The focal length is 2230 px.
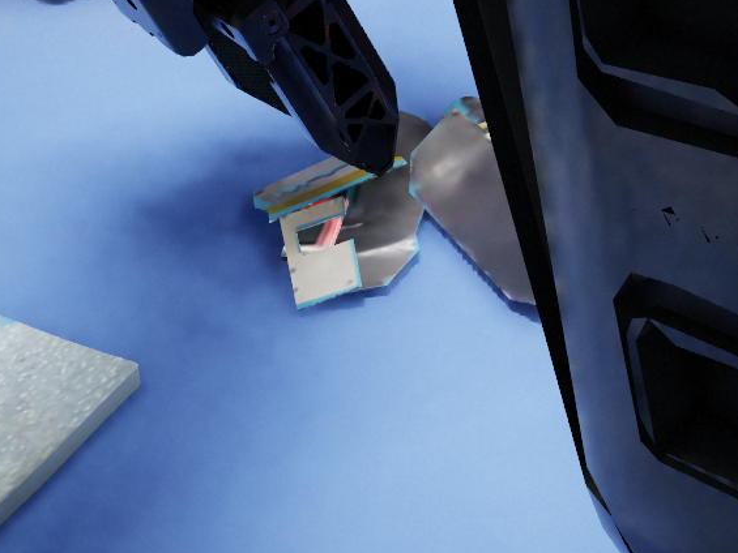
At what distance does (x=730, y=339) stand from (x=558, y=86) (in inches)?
1.54

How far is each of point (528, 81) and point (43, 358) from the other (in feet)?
1.058

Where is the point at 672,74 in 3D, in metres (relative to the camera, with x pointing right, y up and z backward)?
(0.036, 0.024, -0.268)

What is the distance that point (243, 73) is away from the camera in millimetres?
652

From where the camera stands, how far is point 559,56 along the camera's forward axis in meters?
0.281

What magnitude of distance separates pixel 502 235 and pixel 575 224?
0.329 meters

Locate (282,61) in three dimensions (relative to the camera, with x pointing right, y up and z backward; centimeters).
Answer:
(-2.3, 5.8, -60.1)

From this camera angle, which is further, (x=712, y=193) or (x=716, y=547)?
(x=716, y=547)

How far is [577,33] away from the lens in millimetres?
277

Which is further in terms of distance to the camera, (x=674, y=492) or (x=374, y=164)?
(x=374, y=164)

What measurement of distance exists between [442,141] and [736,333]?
1.249ft

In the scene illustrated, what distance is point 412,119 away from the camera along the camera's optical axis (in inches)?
27.17

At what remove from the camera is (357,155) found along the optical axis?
0.636m

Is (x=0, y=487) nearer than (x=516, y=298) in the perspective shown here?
Yes

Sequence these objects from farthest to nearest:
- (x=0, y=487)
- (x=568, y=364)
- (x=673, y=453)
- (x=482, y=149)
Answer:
1. (x=482, y=149)
2. (x=0, y=487)
3. (x=568, y=364)
4. (x=673, y=453)

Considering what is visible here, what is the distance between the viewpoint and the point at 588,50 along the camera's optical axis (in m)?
0.277

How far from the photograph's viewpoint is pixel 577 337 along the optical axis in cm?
31.1

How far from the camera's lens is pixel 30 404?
0.577 meters

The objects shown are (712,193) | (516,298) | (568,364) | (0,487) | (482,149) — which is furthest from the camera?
(482,149)

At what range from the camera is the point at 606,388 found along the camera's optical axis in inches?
12.18

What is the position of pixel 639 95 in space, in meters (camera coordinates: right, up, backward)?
(0.034, 0.023, -0.278)
